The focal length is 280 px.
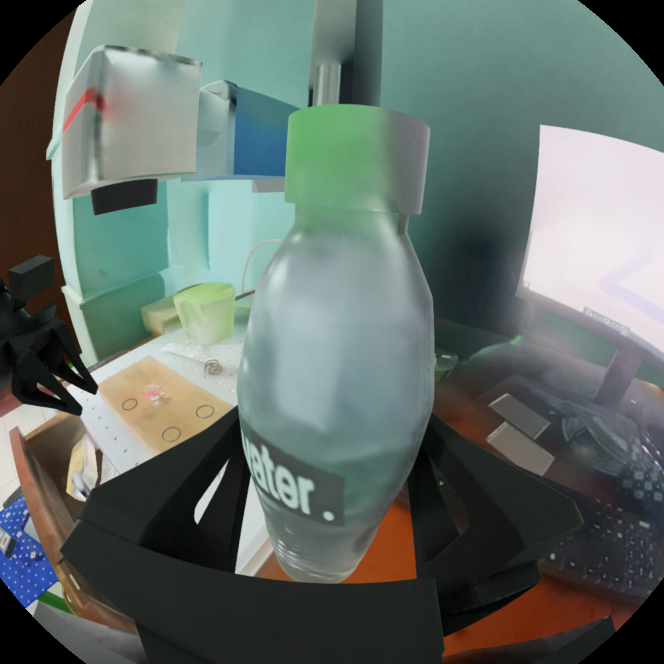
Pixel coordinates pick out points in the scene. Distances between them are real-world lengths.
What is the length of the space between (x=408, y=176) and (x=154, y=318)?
0.538 metres

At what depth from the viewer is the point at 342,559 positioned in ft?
0.345

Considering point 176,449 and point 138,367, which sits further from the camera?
point 138,367

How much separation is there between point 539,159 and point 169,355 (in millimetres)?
662

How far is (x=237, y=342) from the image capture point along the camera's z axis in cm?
43.8

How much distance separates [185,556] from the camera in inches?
1.79

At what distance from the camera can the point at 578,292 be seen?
1.046 ft

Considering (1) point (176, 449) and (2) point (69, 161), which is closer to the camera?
(1) point (176, 449)

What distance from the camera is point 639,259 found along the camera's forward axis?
0.220 metres

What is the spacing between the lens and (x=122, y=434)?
0.245 meters

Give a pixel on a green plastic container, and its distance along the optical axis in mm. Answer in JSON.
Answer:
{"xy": [211, 303], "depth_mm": 392}

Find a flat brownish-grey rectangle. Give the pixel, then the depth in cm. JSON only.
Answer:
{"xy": [510, 441], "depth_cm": 29.7}

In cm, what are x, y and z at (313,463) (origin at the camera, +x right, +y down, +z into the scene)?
(-0.4, 3.1, 6.1)

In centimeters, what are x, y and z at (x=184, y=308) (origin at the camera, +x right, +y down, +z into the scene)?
(-22.1, -3.4, 38.7)

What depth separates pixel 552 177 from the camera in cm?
30.1

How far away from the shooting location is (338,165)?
44mm

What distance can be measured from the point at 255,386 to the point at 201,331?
0.392 metres

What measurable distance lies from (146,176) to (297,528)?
23.4 centimetres

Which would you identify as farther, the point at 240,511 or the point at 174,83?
the point at 174,83

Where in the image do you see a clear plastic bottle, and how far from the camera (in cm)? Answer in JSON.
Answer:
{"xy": [310, 314], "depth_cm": 5.3}

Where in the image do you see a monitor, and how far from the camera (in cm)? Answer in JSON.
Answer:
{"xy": [610, 240], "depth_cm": 25.4}
